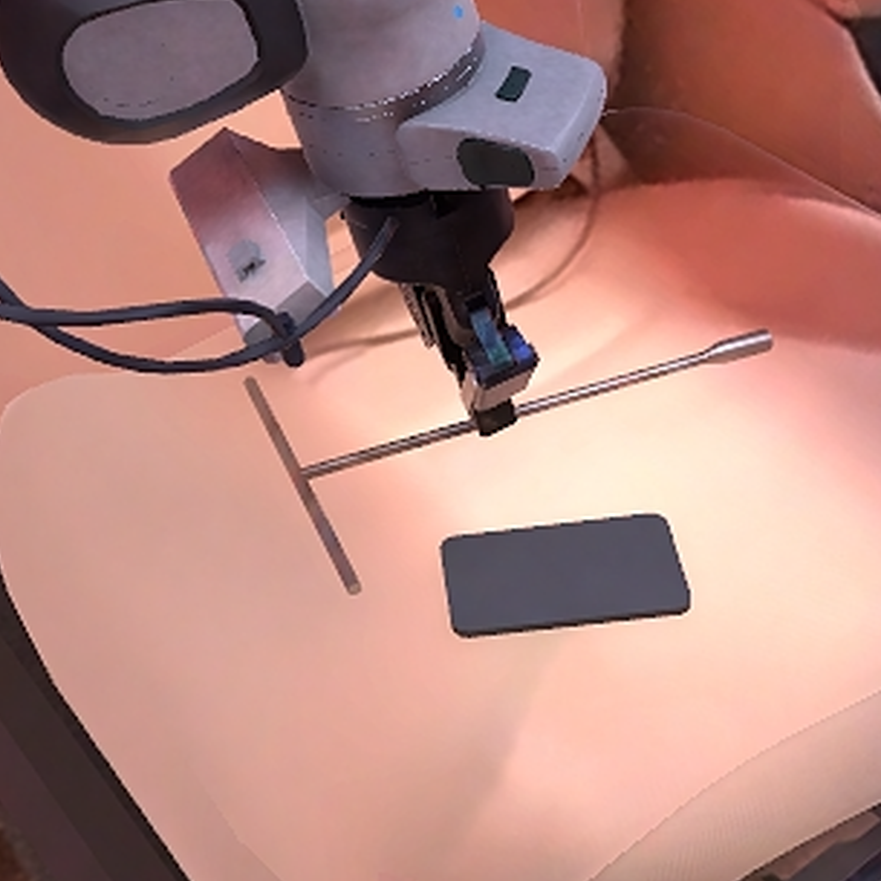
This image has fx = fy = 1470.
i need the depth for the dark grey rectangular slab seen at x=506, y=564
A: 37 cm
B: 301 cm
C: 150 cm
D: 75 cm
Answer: D
